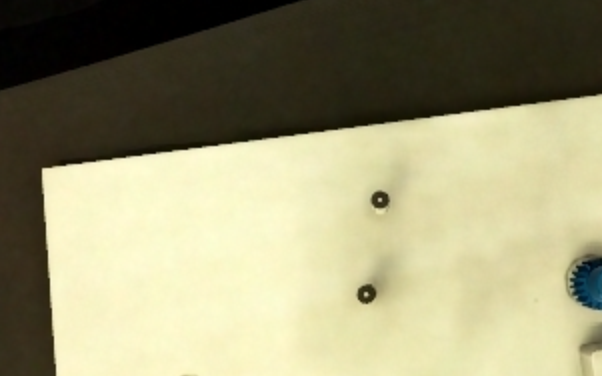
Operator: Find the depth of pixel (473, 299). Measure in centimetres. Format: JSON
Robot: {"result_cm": 19.5}
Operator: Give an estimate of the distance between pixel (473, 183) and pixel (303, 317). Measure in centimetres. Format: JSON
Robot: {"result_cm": 9.8}
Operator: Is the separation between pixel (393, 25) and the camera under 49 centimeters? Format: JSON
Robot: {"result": true}
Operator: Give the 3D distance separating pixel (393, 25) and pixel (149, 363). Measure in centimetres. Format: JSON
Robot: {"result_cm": 19.4}
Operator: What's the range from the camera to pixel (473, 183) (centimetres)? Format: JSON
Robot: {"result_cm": 20.4}
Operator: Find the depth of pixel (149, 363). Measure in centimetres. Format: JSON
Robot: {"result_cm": 21.9}
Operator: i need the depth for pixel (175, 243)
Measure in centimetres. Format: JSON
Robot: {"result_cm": 22.7}
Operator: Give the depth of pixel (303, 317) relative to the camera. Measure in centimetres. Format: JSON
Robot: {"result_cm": 20.9}
